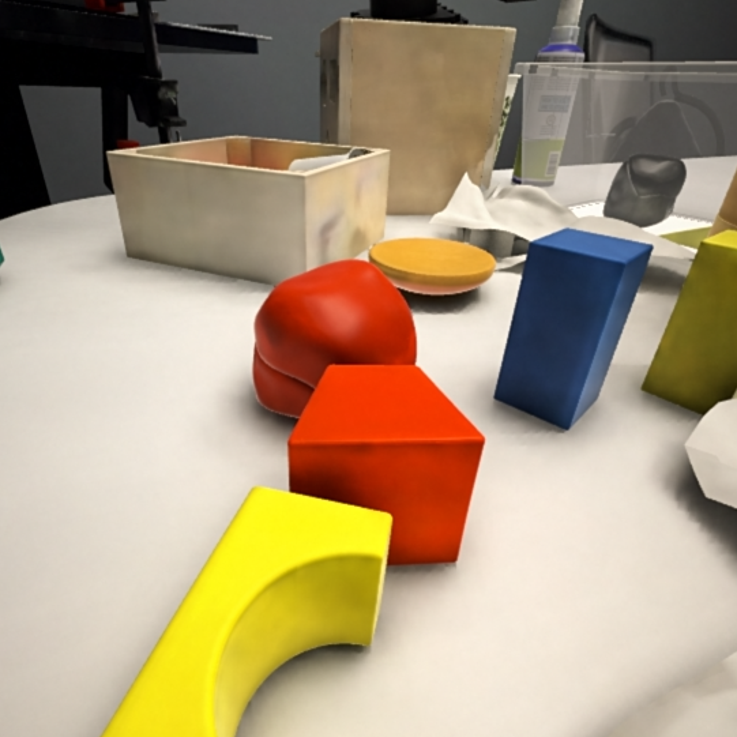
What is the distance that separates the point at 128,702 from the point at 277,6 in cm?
165.6

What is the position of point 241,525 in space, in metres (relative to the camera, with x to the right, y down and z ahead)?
(-0.024, 0.029, 0.089)

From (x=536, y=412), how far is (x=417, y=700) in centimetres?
11.0

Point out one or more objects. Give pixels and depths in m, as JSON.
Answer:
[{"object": "orange round lid", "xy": [458, 260], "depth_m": 0.273}, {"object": "blue block", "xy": [551, 316], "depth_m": 0.162}, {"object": "yellow notched block", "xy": [200, 690], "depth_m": 0.064}]

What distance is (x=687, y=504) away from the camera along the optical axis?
0.145 meters

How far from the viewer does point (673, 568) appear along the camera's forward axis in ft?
0.409

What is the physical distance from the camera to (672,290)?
1.003ft

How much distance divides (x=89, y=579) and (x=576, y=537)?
124mm

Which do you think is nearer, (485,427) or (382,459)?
(382,459)

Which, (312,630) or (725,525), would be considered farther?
(725,525)

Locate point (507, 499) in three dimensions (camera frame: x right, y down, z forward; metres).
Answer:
(0.041, 0.038, 0.143)

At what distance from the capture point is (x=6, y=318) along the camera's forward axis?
0.761 ft

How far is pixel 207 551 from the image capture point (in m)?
0.121

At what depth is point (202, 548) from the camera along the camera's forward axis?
0.400 ft

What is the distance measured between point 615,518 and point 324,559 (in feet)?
0.311

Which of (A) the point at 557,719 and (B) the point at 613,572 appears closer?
(A) the point at 557,719

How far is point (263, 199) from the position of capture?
26.1cm

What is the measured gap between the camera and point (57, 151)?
1259mm
